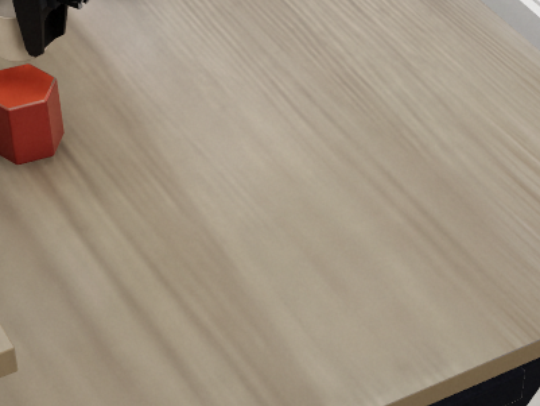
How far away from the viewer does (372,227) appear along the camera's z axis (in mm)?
868

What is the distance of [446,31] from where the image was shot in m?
1.000

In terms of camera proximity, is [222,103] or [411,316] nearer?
[411,316]

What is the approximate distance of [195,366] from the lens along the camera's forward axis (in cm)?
79.4

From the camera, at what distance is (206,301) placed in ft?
2.715

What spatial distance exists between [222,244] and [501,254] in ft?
0.472

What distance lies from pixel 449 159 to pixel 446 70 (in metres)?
0.081

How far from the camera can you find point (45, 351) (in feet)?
2.633

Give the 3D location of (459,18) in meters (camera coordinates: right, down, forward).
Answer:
(0.116, -0.112, 1.010)

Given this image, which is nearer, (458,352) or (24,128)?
(458,352)

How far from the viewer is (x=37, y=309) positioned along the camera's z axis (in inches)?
32.46

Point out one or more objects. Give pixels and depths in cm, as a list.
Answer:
- red hexagonal block (8, 113): 88.5 cm

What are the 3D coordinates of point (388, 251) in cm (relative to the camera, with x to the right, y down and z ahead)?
(6.1, 2.5, 85.4)

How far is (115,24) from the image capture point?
3.312ft

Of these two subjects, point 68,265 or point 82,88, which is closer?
point 68,265

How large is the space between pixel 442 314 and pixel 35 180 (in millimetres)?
238

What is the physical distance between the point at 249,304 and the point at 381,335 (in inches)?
2.70

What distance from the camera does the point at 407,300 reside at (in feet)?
2.713
